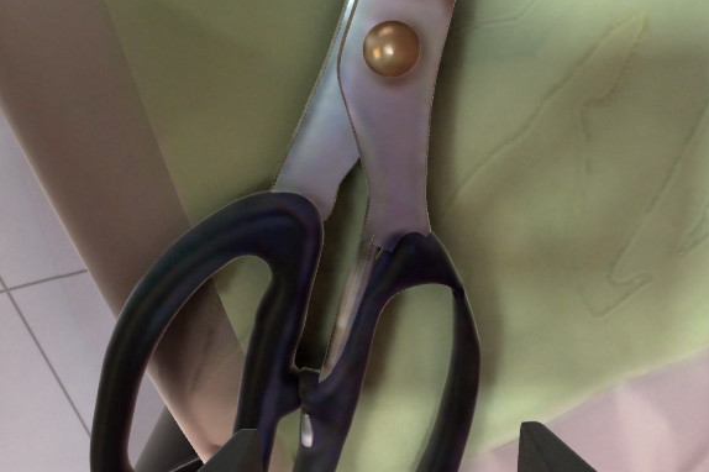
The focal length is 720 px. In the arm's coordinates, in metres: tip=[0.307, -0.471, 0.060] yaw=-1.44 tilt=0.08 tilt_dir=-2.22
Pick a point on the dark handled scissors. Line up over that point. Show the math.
Dark handled scissors: at (277, 227)
Going straight down, the gripper lands at: (376, 324)
Offset right in the picture: about -0.018 m
Offset up in the picture: about 0.024 m
Picture right, in the arm's axes = (cos(yaw), sin(yaw)) = (cos(-1.44), sin(-1.44)) = (0.130, -0.991)
Picture up, in the arm's axes = (-sin(yaw), cos(yaw)) = (0.991, 0.130)
Move = offset right * picture right + offset up * picture up = -0.018 * (0.130, -0.991) + 0.024 * (0.991, 0.130) = (0.021, 0.021) m
Goal = tip + move = (0.307, -0.471) + (0.021, 0.021) = (0.328, -0.450) m
Length of the move = sqrt(0.021^2 + 0.021^2) = 0.030 m
Lined up before the move (within 0.02 m)? 0.030 >= 0.02, so no
